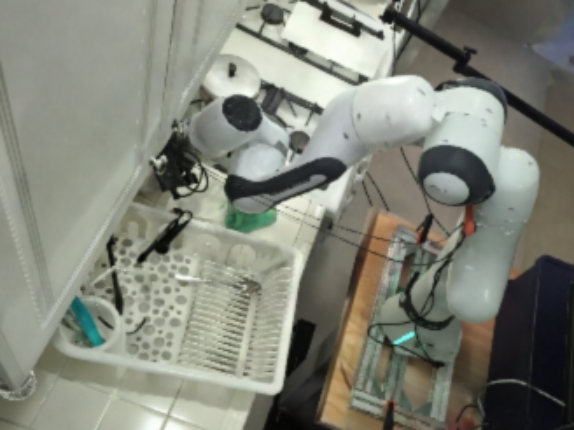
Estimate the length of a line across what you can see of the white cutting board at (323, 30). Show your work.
Real span ≈ 29.3 cm
Edge pixels: (290, 15), (381, 57)
Apparent span = √((381 - 290)² + (57 - 15)²) = 100 px
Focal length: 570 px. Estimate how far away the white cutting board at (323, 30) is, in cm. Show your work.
Distance from the camera = focal length × real span / apparent span = 570 × 29.3 / 100 = 167.0 cm
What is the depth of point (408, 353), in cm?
138.8
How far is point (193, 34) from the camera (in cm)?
74.6
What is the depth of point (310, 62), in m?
1.679
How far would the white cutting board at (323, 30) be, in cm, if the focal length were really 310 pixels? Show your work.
Distance from the camera = focal length × real span / apparent span = 310 × 29.3 / 100 = 90.8 cm
